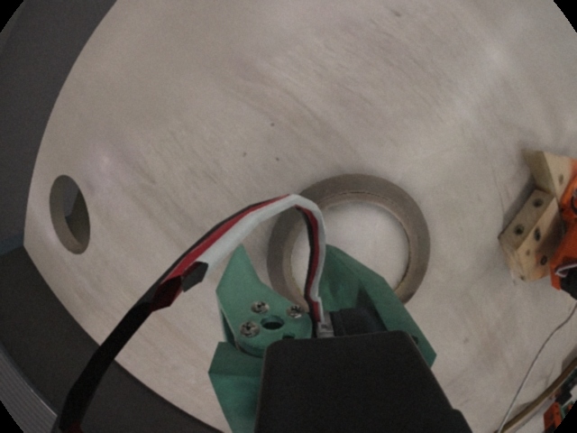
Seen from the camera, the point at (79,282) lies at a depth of 16.6 cm.
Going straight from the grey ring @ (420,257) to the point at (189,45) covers 19.7 cm.
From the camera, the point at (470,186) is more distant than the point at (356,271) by 3.6 cm.
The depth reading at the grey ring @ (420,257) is 13.1 cm.
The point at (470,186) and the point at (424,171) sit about 3.8 cm from each other.
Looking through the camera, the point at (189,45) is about 11.1 cm away.
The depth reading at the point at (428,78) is 10.7 cm.
